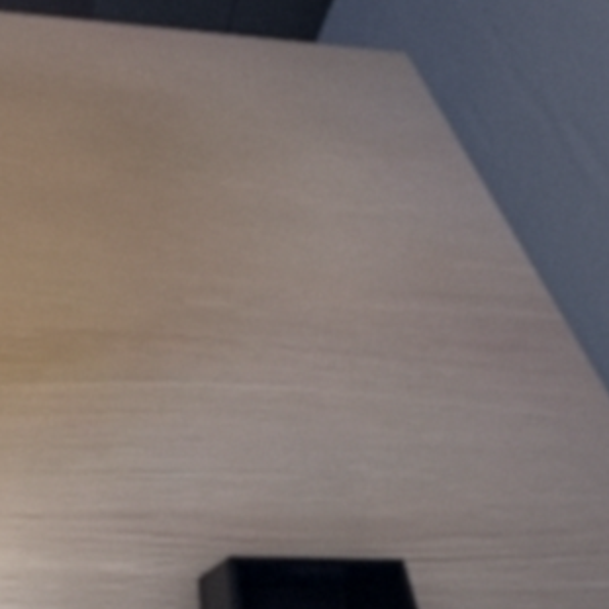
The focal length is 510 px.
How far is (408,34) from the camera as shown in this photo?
55.9 cm

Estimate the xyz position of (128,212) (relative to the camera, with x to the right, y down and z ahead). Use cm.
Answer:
(-9.2, -4.5, 24.4)

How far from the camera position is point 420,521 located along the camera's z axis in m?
0.207

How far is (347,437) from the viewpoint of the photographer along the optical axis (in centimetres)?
21.6

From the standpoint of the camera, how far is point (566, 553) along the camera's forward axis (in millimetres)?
225

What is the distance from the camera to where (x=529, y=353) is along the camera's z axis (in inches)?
11.26

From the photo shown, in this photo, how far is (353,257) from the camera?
28.4cm

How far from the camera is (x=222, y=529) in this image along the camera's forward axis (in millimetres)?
172

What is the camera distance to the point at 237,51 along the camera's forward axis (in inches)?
14.77

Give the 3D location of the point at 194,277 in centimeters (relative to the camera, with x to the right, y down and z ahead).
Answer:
(-5.6, -1.2, 23.5)

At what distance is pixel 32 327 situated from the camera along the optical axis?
7.26 inches

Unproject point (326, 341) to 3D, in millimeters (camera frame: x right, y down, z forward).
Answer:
(1, 18, 242)
